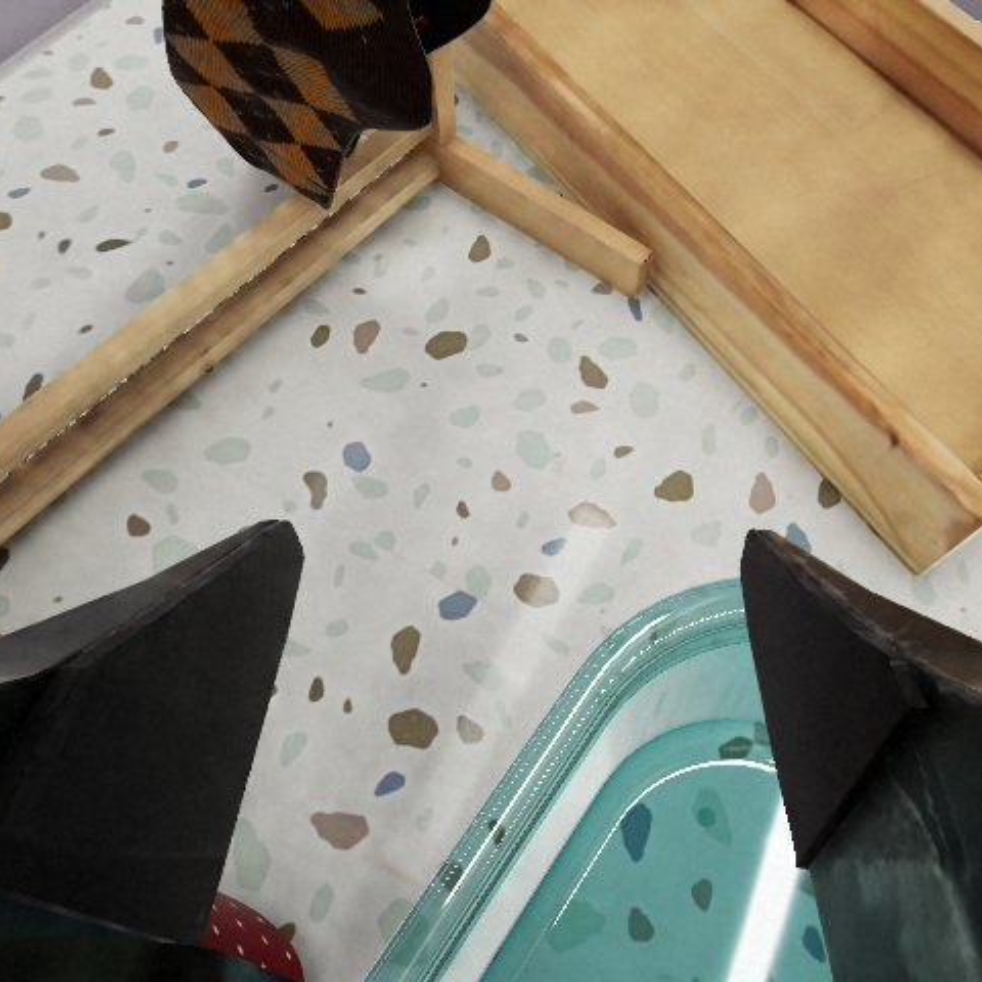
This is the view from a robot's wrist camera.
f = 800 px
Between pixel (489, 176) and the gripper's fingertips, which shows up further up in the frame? Pixel (489, 176)
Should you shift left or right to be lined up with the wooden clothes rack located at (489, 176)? Left
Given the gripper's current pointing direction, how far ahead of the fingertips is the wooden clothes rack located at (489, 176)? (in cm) Around 28cm
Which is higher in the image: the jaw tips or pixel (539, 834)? The jaw tips
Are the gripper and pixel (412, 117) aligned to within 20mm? Nope
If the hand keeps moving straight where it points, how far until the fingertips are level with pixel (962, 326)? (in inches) Around 9in
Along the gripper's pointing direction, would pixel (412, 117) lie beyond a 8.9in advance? Nope
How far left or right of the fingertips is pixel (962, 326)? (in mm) 208mm to the right
